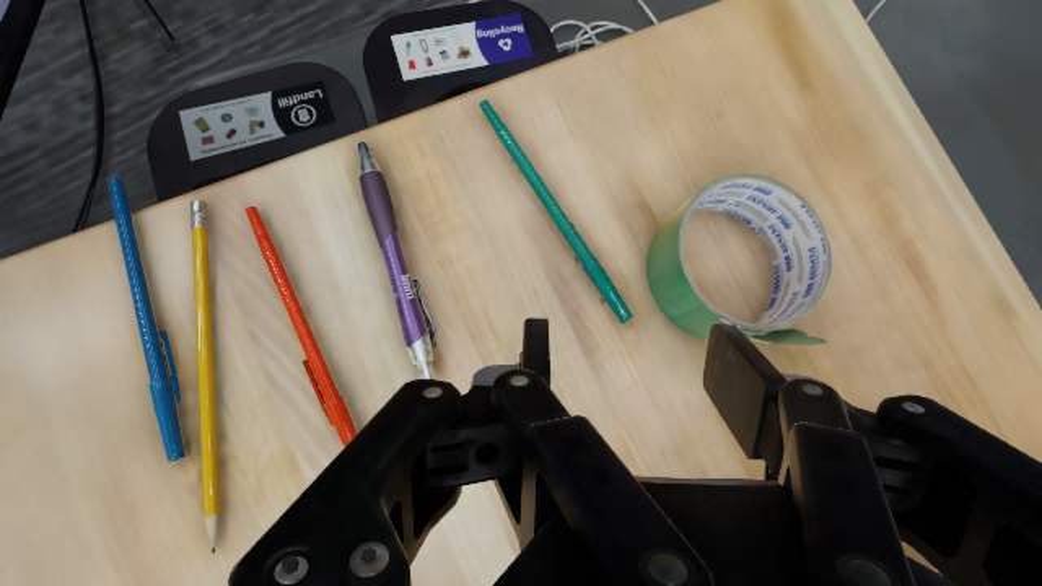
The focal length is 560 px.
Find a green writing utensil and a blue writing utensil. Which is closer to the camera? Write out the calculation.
Green writing utensil: at (577, 246), depth ≈ 31.3 cm
Blue writing utensil: at (157, 370), depth ≈ 27.4 cm
Depths: 27.4 < 31.3
Closer to the camera: blue writing utensil
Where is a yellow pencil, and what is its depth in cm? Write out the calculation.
Location: (209, 415)
Edges: (197, 200), (213, 553)
Size in the image = sqrt((213 - 197)^2 + (553 - 200)^2) = 353 px
Real size ≈ 17.7 cm
Distance from the camera = focal length * real size / size in the image = 560 * 17.7 / 353 = 28.1 cm
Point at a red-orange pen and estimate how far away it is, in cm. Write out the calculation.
Location: (319, 368)
Edges: (250, 206), (332, 398)
Size in the image = sqrt((332 - 250)^2 + (398 - 206)^2) = 209 px
Real size ≈ 11.2 cm
Distance from the camera = focal length * real size / size in the image = 560 * 11.2 / 209 = 30.0 cm
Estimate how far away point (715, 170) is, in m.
0.34
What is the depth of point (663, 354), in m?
0.32
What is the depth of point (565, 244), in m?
0.32
